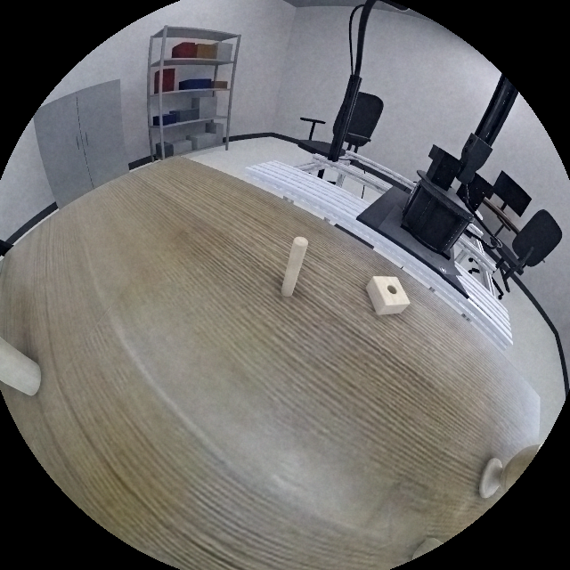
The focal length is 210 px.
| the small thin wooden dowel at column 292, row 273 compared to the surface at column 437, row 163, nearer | small thin wooden dowel at column 292, row 273 |
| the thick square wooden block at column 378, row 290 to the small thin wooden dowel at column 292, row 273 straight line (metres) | 0.075 |
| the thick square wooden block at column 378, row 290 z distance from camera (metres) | 0.158 |
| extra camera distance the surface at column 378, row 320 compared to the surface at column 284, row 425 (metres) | 0.058 |
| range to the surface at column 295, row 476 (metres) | 0.080 |
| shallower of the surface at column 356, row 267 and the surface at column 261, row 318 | surface at column 261, row 318 |
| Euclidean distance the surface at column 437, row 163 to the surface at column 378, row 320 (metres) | 0.212 |
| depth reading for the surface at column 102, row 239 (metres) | 0.163 |
